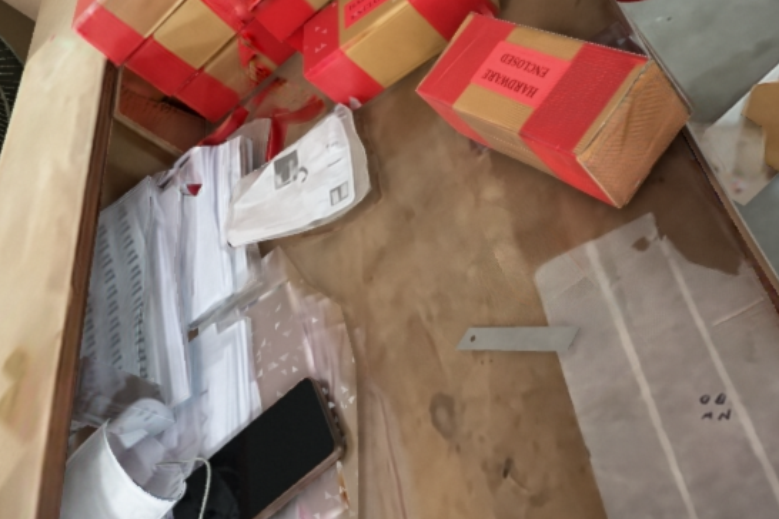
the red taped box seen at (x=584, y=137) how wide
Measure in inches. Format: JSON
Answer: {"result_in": 3.8}
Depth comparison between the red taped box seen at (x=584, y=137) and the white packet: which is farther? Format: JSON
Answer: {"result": "white packet"}
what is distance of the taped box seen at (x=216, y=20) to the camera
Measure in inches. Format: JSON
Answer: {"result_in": 34.5}
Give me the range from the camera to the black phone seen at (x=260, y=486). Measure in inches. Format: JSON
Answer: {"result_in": 23.8}
